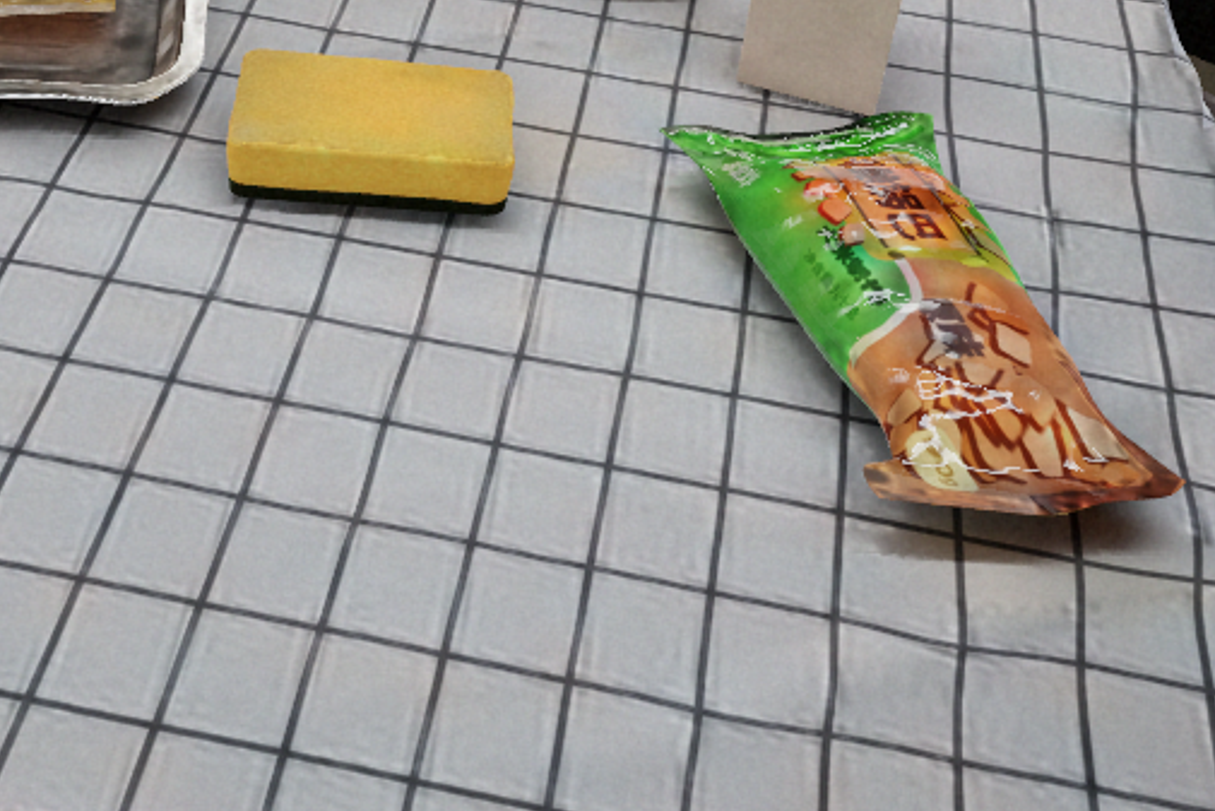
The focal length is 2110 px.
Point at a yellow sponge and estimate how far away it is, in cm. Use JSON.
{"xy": [376, 162], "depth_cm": 79.6}
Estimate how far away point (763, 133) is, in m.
0.877
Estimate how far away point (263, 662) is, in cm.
63.3
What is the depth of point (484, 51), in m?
0.912
